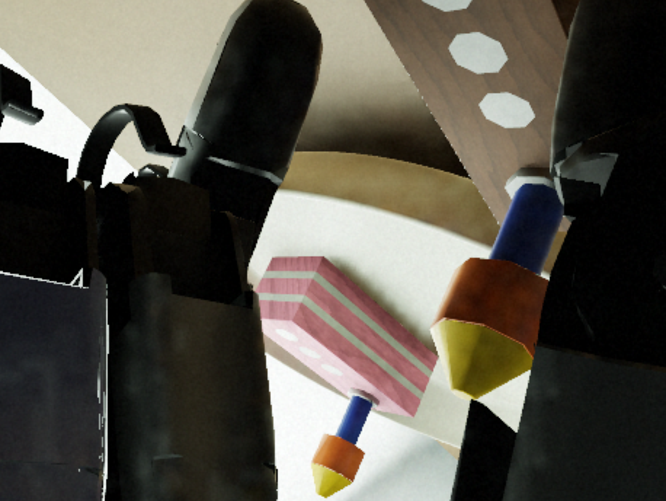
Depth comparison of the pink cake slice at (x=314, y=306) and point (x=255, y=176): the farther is the pink cake slice at (x=314, y=306).
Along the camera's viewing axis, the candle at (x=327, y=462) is 0.302 m out.
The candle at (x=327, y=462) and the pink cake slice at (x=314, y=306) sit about 0.065 m from each other.
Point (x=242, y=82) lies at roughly 0.127 m from the camera.
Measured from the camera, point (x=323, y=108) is 0.217 m away.
